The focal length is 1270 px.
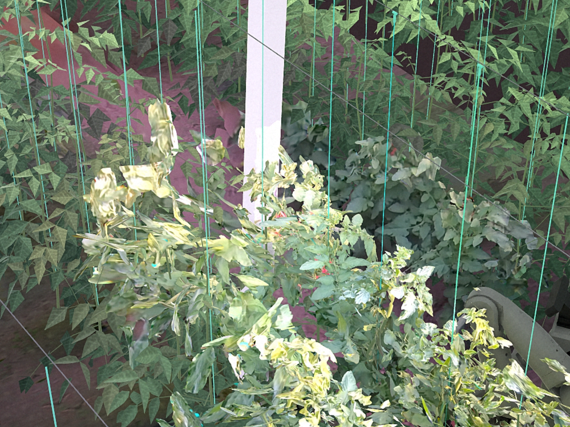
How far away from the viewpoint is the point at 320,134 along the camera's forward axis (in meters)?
6.049

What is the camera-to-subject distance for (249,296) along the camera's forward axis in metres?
4.307

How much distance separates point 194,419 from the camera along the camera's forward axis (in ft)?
13.820

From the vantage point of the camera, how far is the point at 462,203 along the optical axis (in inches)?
205.68

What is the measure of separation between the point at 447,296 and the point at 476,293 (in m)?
1.369

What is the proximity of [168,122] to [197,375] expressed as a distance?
1.245 meters

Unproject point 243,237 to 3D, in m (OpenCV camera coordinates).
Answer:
(-0.162, 0.093, 4.951)

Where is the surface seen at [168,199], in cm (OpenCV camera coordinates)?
(-48.2, -5.7, 525.6)

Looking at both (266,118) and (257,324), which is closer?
(257,324)

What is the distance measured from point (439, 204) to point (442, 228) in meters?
0.417

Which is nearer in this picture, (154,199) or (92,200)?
(92,200)

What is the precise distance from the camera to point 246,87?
15.578 feet

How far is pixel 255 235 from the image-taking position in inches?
200.13

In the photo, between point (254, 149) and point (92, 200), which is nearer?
point (92, 200)

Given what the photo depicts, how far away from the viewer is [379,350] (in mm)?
4256

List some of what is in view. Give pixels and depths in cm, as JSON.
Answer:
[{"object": "tomato plant", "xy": [447, 394], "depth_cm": 418.6}]

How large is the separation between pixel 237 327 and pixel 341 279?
40.7cm

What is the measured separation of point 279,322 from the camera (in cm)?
420.1
